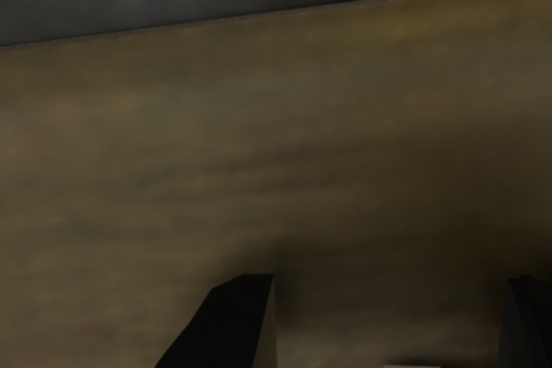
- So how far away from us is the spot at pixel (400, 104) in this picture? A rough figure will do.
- 13 centimetres
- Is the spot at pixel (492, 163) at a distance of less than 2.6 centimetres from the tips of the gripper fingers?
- no
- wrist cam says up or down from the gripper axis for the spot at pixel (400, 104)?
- up
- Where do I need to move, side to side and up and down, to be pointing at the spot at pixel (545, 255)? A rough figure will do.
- 3 centimetres to the right, 1 centimetre up
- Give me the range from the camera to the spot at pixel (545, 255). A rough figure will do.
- 15 centimetres
